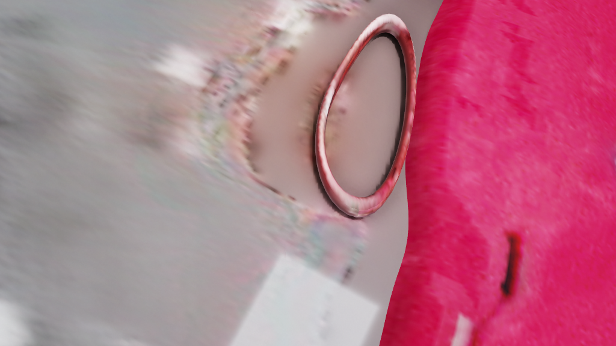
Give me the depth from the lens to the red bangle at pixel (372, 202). 19.9 centimetres
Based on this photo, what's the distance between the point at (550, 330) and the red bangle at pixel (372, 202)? 8.4 centimetres
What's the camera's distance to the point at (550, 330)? 19.6 centimetres
